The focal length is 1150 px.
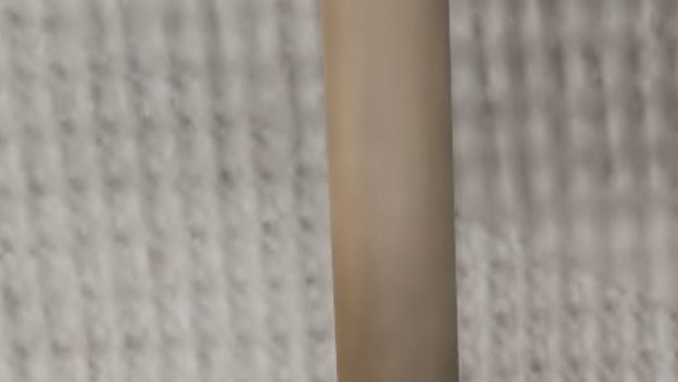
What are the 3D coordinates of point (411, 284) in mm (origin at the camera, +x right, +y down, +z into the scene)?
(9, 11, 137)

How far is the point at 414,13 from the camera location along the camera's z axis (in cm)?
13.3

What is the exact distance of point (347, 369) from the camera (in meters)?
0.142

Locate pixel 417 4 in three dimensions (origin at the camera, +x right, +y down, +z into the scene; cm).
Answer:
(0.9, -2.2, 13.3)

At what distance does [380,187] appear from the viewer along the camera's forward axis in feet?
0.443

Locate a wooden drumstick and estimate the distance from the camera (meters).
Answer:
[395, 136], 0.134 meters

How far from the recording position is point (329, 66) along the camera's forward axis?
13.7cm

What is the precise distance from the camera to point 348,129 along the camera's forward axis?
0.445 feet

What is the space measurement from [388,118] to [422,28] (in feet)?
0.037

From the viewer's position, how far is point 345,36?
0.134 meters

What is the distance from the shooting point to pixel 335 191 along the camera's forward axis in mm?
139

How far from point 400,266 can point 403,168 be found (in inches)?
0.46

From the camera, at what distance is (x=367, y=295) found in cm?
13.8
